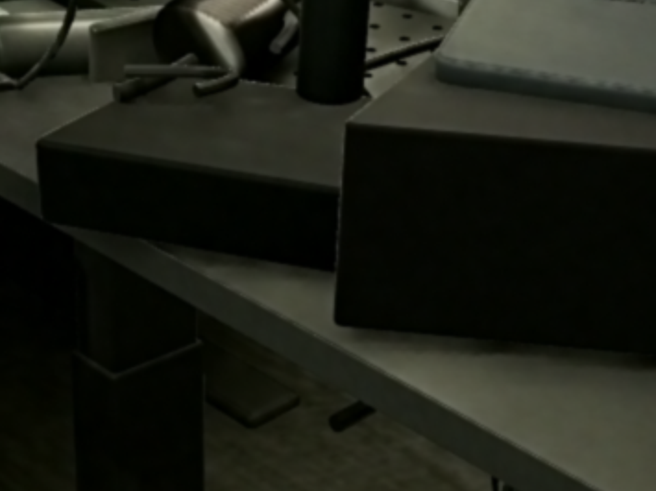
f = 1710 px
- Depth estimate for the surface at <627, 277>, please. Report lengths in mm. Tell me briefly.
- 643 millimeters, roughly.
- Nearer to camera: the surface at <23, 442>, or the surface at <202, 296>? Tell me briefly.
- I'd say the surface at <202, 296>.
- Report the depth value at the surface at <359, 41>. Report lengths in mm. Tell me briefly.
- The depth is 754 millimeters.
- I'd like the distance from the camera to the surface at <291, 207>. Report lengths in mm. Tell me briefly.
- Estimated at 701 millimeters.
